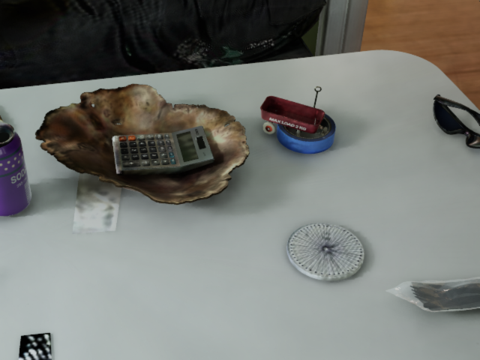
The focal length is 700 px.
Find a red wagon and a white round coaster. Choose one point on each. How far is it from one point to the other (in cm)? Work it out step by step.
Red wagon: at (274, 105), depth ≈ 115.4 cm
White round coaster: at (320, 249), depth ≈ 93.4 cm
Offset across the image ≈ 22.3 cm
Depth offset = 115.4 - 93.4 = 22.0 cm
Straight-line distance = √(offset across the image² + depth offset²) = √(22.3² + 22.0²) = 31.3 cm
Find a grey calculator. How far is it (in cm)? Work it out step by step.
Pixel: (165, 150)
Opposite edges: (114, 158), (209, 147)
Size in pixels = √((209 - 114)² + (158 - 147)²) = 96 px
Actual size ≈ 14.1 cm
Distance = focal length × actual size / size in pixels = 700 × 14.1 / 96 = 102.8 cm
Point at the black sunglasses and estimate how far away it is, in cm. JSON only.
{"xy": [449, 124], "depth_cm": 117.9}
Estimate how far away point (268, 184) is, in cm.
104.6
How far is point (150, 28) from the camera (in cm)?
162.8
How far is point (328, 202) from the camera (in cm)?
102.2
